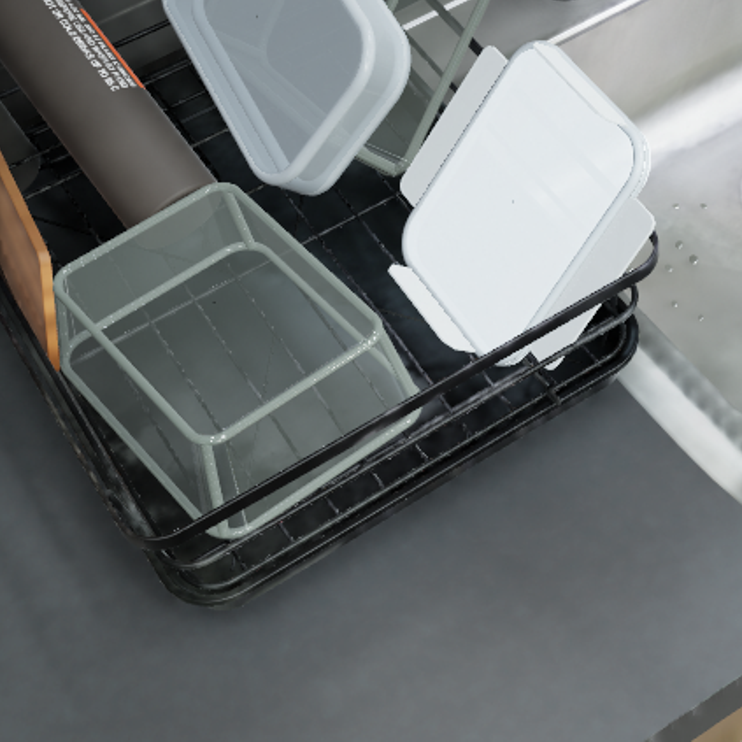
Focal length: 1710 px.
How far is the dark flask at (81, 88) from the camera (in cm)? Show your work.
Actual span ≈ 5.6 cm
Edges: (43, 117), (122, 58)
Apparent span = √((122 - 43)² + (117 - 58)²) = 99 px
Depth = focal length · actual span / apparent span = 1710 · 5.6 / 99 = 96.7 cm
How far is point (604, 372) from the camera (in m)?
0.933
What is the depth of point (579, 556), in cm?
91.5
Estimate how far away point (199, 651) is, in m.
0.893
